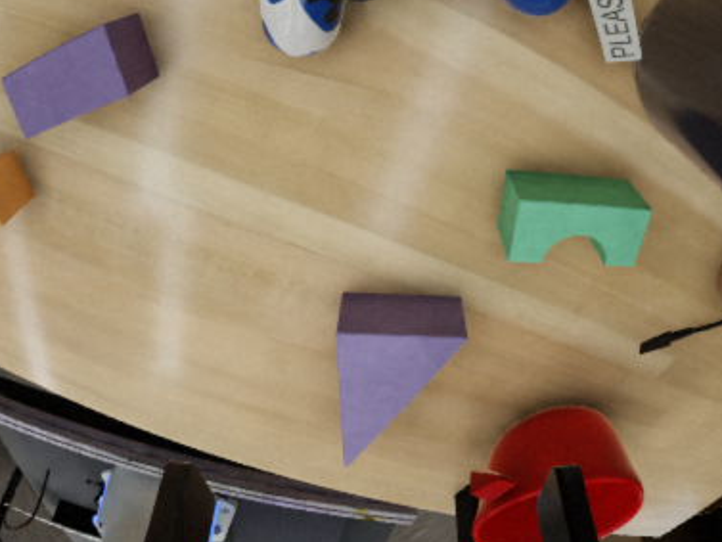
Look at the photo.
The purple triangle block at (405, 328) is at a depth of 28 centimeters.
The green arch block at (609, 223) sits 22 centimeters from the camera.
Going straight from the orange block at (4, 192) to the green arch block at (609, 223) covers 35 centimeters.
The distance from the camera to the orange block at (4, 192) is 25 centimeters.
